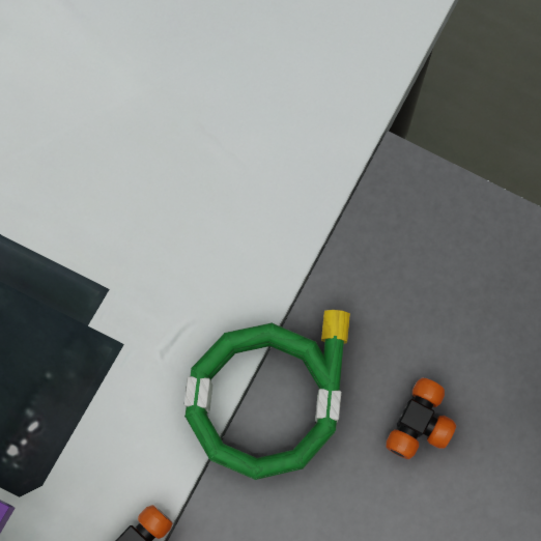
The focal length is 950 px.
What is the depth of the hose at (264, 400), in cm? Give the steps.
Physical span ≈ 8.8 cm
Edges: (185, 418), (339, 384)
Span in the image = √((339 - 185)² + (418 - 384)²) = 158 px
Distance = focal length · physical span / span in the image = 950 · 8.8 / 158 = 52.9 cm
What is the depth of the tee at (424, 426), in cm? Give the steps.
Physical span ≈ 4.6 cm
Edges: (408, 459), (444, 389)
Span in the image = √((444 - 408)² + (459 - 389)²) = 79 px
Distance = focal length · physical span / span in the image = 950 · 4.6 / 79 = 55.3 cm
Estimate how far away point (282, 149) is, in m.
0.59
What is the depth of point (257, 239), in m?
0.57
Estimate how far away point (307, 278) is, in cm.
58.3
